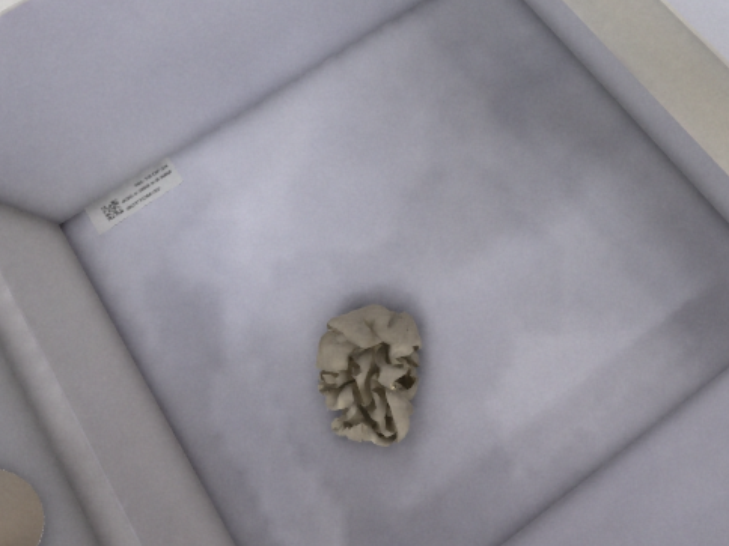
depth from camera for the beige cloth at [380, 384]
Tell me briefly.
I'd estimate 233 millimetres.
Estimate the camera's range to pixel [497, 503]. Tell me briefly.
Depth: 243 millimetres.
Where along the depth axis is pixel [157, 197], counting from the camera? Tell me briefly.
About 289 millimetres from the camera.
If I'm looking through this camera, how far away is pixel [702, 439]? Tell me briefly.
Estimated at 213 millimetres.
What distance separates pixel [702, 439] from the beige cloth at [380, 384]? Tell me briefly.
It comes to 187 millimetres.
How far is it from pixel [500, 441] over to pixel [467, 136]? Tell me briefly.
I'd say 224 millimetres.
